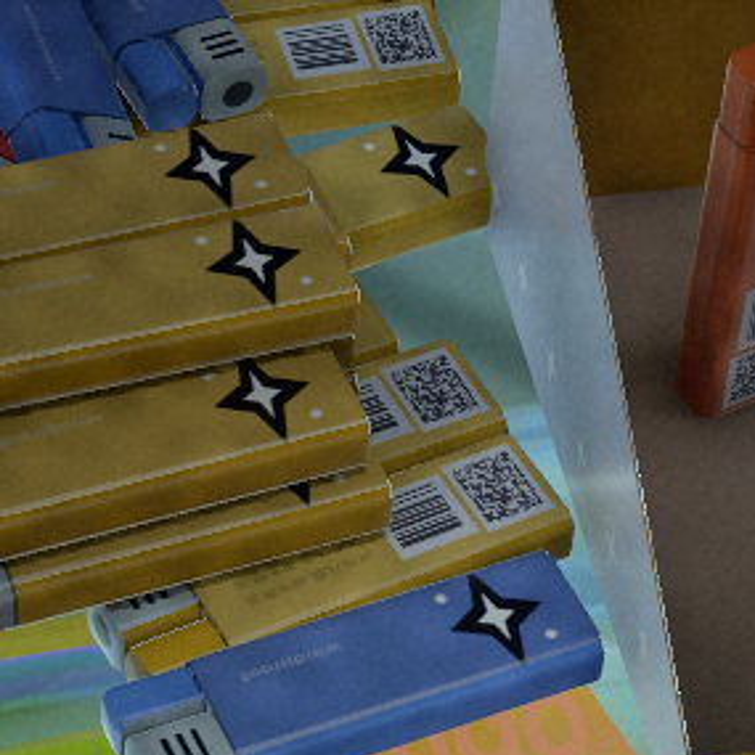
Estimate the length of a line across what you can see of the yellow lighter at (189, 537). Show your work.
Real span ≈ 1.1 cm
Edge pixels: (183, 514), (201, 576)
Apparent span = √((201 - 183)² + (576 - 514)²) = 65 px
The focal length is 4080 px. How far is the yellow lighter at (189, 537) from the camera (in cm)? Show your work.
Depth = focal length · real span / apparent span = 4080 · 1.1 / 65 = 69.0 cm
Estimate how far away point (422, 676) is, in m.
0.679
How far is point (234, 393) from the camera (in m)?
0.685
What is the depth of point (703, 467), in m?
0.733
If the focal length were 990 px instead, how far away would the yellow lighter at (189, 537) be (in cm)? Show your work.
Depth = focal length · real span / apparent span = 990 · 1.1 / 65 = 16.8 cm
